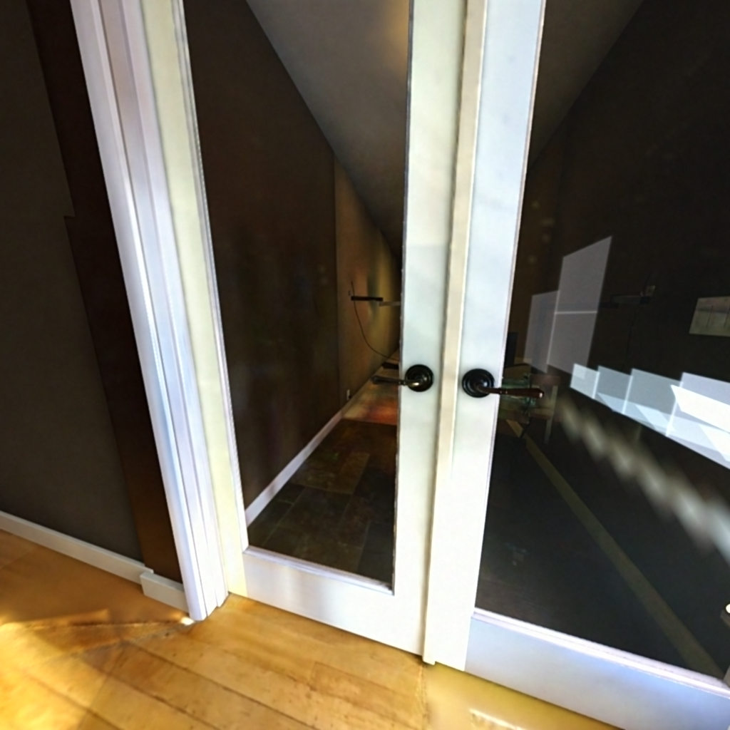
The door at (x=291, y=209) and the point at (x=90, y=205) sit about 55.5 centimeters from each other.
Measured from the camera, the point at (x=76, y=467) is 91.4 centimeters away.
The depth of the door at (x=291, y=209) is 58.2 centimeters.
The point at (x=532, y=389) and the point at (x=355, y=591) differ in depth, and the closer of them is the point at (x=532, y=389).
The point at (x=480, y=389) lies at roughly 49.1 centimeters from the camera.
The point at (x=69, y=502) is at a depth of 98.4 centimeters.
